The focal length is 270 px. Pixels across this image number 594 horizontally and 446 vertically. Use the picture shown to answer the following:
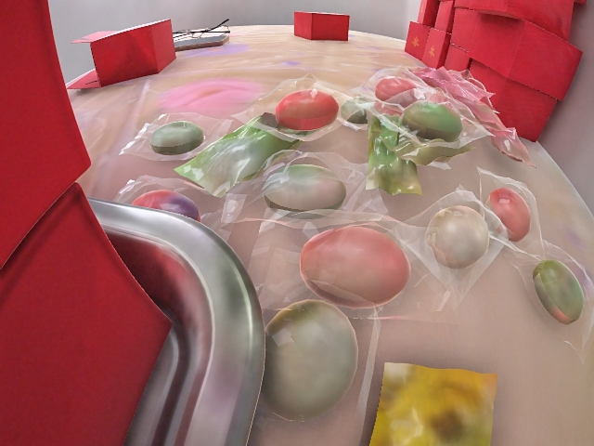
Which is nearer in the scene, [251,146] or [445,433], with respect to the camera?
[445,433]

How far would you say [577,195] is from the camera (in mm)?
115

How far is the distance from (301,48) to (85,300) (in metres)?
0.350

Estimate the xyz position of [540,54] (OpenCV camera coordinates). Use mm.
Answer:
(175, -121, 108)

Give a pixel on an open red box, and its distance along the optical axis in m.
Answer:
(119, 56), 0.195 m

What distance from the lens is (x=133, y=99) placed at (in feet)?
0.557

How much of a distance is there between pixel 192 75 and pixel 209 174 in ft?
0.603

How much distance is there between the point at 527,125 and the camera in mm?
153

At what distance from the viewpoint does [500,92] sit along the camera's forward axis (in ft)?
0.474

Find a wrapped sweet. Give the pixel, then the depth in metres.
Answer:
[503, 198], 0.076 metres

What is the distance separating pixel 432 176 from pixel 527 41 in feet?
0.474

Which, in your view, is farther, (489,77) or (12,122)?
(489,77)

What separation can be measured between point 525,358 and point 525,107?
0.638 ft

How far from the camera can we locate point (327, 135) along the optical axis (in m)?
0.128

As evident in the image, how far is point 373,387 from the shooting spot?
0.052 metres

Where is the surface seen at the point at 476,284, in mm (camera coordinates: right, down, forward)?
(58, 20, 71)

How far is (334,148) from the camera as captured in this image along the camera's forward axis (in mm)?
120

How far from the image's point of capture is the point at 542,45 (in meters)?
0.103

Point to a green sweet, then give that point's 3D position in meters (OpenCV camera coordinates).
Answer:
(570,305), at (0.085, 0.026, 0.050)

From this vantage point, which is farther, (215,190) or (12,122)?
(215,190)
